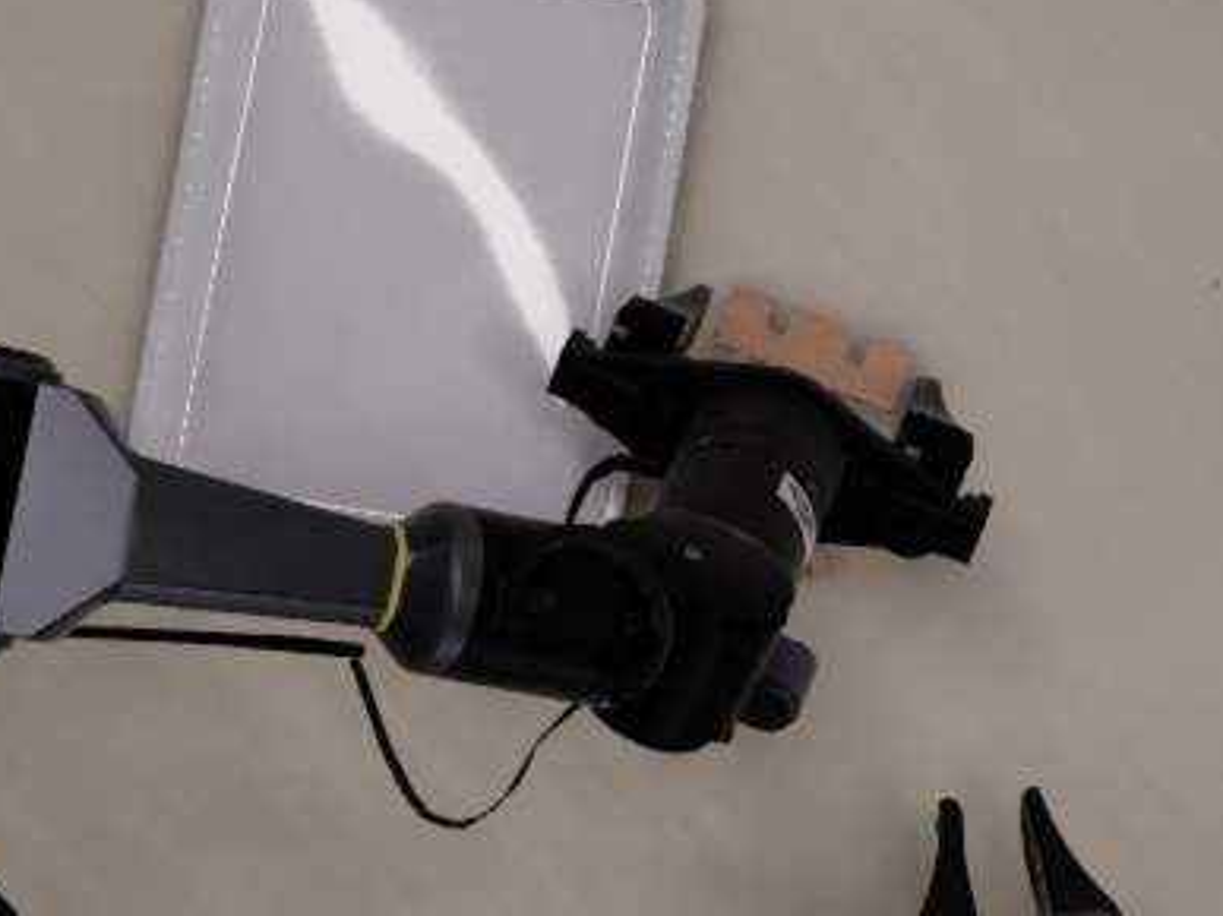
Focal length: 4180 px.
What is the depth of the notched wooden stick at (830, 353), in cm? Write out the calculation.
Real span ≈ 7.4 cm
Edges: (723, 312), (903, 382)
Span in pixels = √((903 − 723)² + (382 − 312)²) = 193 px
Distance = focal length × real span ÷ span in pixels = 4180 × 7.4 ÷ 193 = 160.3 cm
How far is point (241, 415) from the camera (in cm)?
163.4
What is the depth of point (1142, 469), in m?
1.598
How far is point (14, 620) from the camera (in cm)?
129.3
